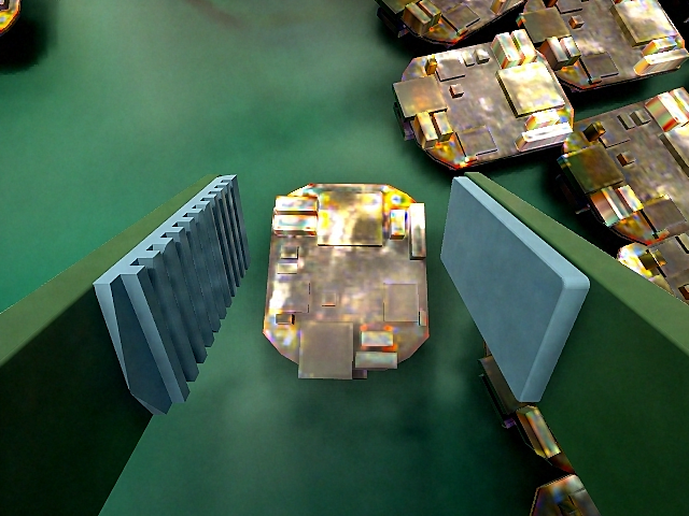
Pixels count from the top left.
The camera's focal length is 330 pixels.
distance from camera to the surface at x=672, y=36 (inches): 4.9
the surface at x=281, y=47 distance from lens (inches): 5.6
true distance the surface at x=151, y=468 to the surface at x=267, y=111 (inches): 5.1
depth of the surface at x=237, y=458 (inches): 3.9
deeper object, the surface at x=127, y=96 vs the surface at x=151, y=468: surface at x=127, y=96
d(the surface at x=127, y=96, the surface at x=237, y=458) (inches): 5.6
